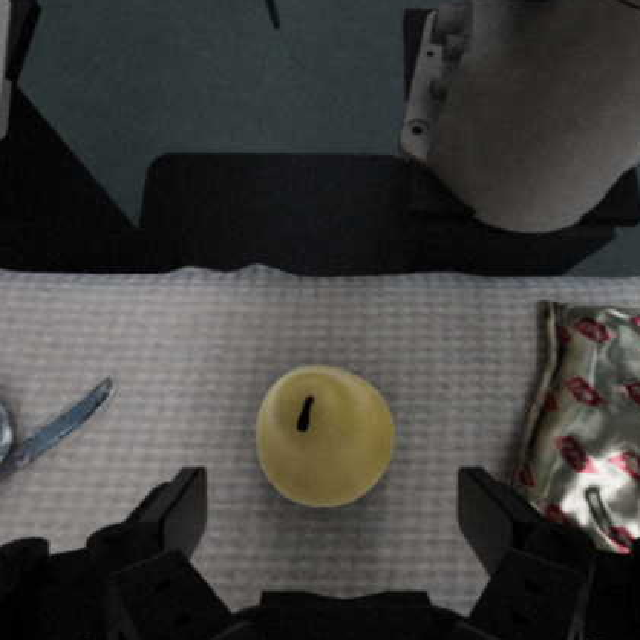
In terms of distance to the camera, between the surface at (634, 625) and the yellow fruit located at (345, 432) the larger belongs to the yellow fruit located at (345, 432).
In terms of distance to the camera, between the surface at (363, 397) and the silver knife located at (66, 420) the larger belongs to the silver knife located at (66, 420).
In terms of distance to the camera, between the surface at (617, 622) and the surface at (623, 48) the larger belongs to the surface at (623, 48).
The distance between the lens and the surface at (582, 363) is 9.3 in.
The range from the camera to the surface at (337, 519) is 9.2 in.
Looking through the camera, the surface at (80, 401) is about 9.9 in away.
In the real scene, the surface at (80, 401) and the yellow fruit located at (345, 432) are separated by 7.3 in, point to point.
